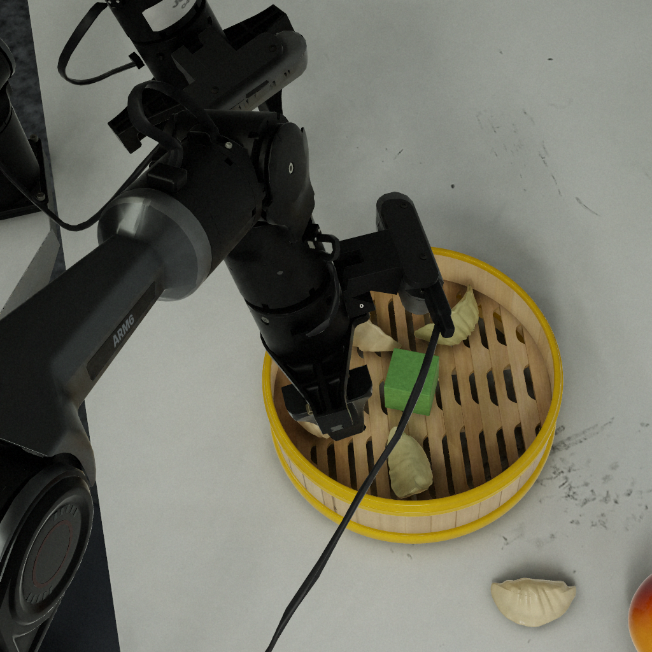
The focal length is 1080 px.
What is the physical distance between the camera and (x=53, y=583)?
0.399 m

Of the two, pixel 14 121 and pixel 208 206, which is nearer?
pixel 208 206

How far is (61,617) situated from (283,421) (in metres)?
0.678

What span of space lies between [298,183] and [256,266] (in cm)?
5.5

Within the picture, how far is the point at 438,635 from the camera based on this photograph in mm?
746

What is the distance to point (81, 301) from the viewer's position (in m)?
0.446

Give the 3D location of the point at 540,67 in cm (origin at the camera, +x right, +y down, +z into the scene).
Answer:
(20.0, -24.1, 101.1)

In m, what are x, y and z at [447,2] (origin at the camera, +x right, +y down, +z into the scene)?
(0.120, -0.318, 1.064)

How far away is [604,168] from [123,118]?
42.9 cm

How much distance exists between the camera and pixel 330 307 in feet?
2.079

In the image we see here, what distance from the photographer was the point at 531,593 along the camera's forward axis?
0.731 m

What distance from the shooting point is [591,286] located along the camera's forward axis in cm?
88.3

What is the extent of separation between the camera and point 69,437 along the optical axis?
39.3 centimetres

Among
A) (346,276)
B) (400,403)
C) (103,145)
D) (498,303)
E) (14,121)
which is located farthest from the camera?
(103,145)

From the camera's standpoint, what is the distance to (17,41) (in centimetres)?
215.8

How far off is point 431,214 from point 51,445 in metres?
0.594

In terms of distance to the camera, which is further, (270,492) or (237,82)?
(270,492)
